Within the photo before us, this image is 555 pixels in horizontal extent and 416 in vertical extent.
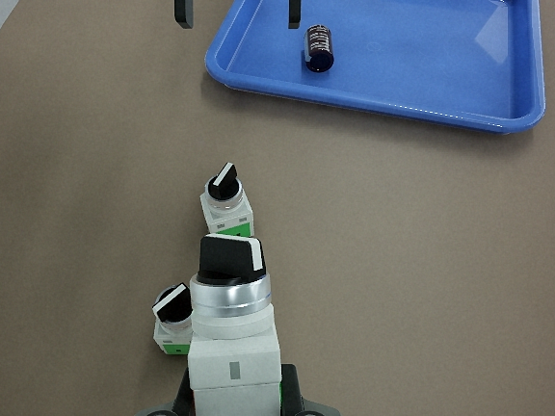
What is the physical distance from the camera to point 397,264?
38.7 cm

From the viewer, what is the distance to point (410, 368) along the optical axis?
1.117 ft

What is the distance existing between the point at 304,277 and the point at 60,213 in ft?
0.730

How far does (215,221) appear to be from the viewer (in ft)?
1.194

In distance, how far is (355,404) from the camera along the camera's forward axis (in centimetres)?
32.6

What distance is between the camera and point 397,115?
47.2 cm

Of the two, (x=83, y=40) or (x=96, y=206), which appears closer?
(x=96, y=206)

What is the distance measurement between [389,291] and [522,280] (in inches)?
4.10

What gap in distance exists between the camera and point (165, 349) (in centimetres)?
33.3

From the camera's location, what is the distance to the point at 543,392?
33.2 centimetres

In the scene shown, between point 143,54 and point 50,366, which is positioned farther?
point 143,54

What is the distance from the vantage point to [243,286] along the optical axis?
0.157 meters

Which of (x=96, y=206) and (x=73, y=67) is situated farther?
(x=73, y=67)

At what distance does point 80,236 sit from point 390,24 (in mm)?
415

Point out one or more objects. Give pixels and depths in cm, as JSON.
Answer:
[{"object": "white switch", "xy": [243, 314], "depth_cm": 15.8}, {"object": "small component", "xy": [314, 45], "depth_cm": 49.6}]

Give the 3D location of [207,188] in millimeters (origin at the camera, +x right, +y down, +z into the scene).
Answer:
(-53, -15, 356)

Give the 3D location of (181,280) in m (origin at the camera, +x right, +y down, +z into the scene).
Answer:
(-0.077, 0.058, 0.378)

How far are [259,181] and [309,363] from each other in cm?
16.9
